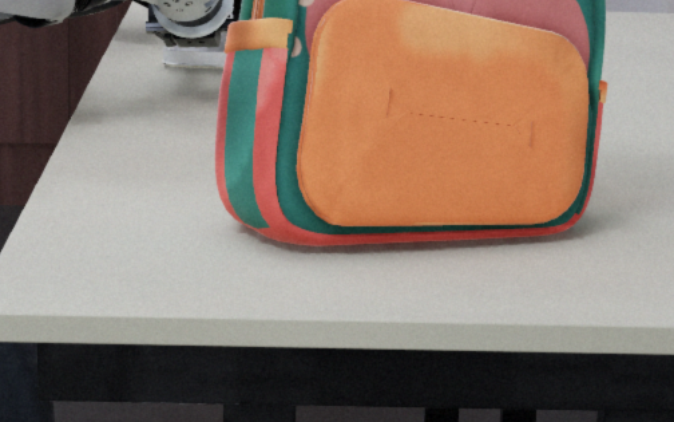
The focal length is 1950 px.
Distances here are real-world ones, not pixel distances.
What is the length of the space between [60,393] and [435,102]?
279 mm

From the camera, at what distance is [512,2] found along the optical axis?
1.18 m

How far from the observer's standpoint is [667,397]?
1.06 m

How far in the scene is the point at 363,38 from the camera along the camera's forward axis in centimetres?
112.8

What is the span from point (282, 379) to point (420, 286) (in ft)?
0.32

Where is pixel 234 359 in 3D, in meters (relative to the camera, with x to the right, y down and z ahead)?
(-0.055, 0.080, 1.049)

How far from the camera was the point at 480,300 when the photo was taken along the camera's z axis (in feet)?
3.50

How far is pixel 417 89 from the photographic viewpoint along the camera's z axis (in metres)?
1.14

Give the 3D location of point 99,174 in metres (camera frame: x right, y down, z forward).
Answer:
(-0.162, -0.025, 1.332)

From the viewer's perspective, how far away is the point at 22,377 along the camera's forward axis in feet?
5.64

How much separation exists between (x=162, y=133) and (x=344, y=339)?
1.587ft

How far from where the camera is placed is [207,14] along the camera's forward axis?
1.59m

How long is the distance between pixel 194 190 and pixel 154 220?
84 millimetres

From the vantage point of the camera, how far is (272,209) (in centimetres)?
113.8

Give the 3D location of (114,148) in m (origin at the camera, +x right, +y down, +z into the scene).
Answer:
(-0.162, -0.046, 1.417)

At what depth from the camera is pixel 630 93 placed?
1701 mm
